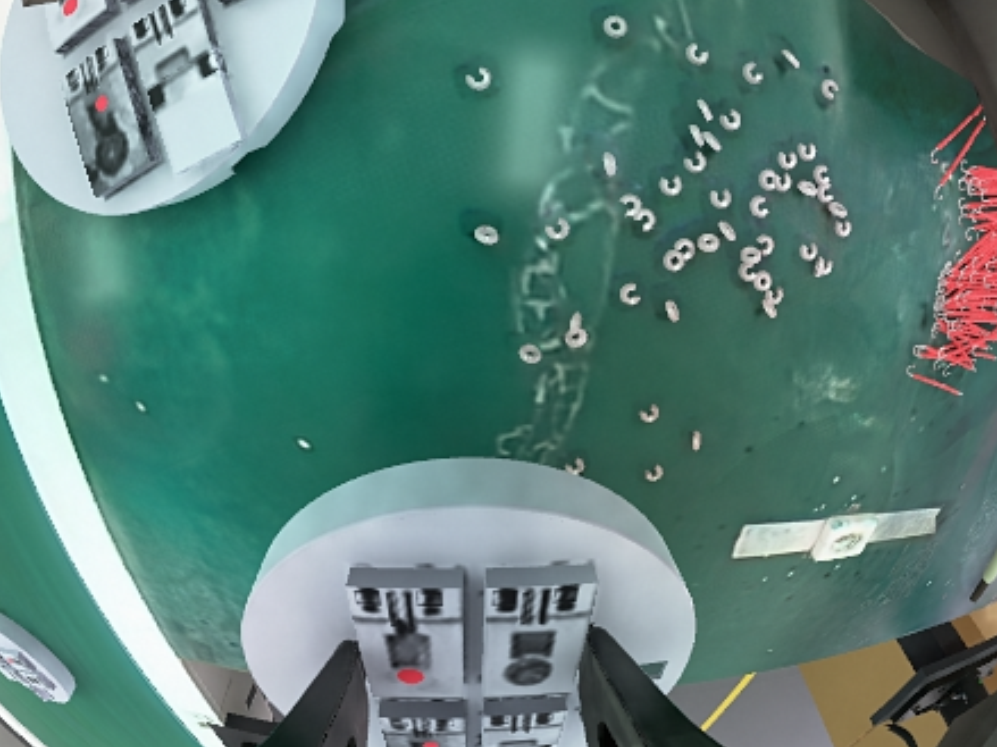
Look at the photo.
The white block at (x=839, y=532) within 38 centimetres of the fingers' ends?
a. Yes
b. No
a
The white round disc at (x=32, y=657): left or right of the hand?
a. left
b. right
a
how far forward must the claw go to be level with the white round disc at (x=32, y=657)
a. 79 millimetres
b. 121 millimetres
a
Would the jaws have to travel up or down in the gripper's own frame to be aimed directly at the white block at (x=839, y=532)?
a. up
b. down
b
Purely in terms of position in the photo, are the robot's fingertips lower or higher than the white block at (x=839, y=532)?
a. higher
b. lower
b
